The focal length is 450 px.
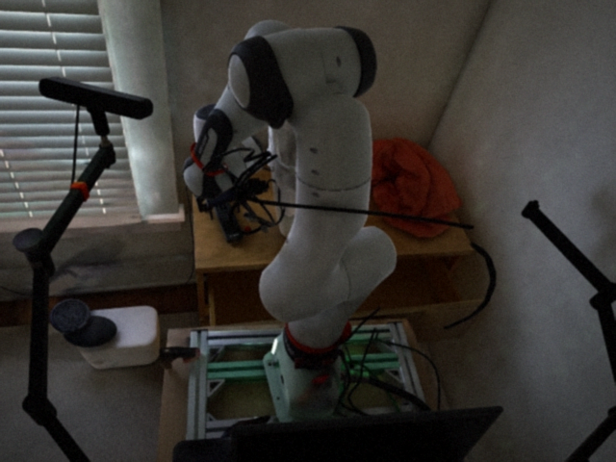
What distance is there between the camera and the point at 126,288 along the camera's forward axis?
1.918m

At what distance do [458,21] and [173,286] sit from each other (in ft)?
4.906

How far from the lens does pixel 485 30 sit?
1335mm

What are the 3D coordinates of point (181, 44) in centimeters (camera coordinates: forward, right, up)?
(120.4, -34.0, 50.1)

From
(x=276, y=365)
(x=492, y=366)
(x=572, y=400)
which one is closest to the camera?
(x=276, y=365)

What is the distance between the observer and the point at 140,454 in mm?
1517

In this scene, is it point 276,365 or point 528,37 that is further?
point 528,37

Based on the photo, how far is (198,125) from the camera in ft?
3.173

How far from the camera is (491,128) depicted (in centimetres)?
132.4

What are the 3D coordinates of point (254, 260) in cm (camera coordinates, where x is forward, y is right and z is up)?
(118.5, -14.2, -7.8)

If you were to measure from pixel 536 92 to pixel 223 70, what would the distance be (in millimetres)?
844

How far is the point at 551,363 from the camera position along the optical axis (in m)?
1.121

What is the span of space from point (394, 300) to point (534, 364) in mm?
429

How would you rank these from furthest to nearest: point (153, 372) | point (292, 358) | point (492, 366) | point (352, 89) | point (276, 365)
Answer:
point (153, 372), point (492, 366), point (276, 365), point (292, 358), point (352, 89)

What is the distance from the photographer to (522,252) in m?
1.211

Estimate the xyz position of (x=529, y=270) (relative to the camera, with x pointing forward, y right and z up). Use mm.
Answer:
(1184, 587, -106)

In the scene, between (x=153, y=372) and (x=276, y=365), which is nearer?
(x=276, y=365)

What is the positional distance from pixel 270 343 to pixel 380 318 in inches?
12.77

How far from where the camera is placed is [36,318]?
0.590 metres

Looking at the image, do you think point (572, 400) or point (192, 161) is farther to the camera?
point (572, 400)

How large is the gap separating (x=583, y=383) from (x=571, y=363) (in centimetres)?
5.0

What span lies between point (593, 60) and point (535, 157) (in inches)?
10.13

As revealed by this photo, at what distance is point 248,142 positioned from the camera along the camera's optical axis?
0.962 meters
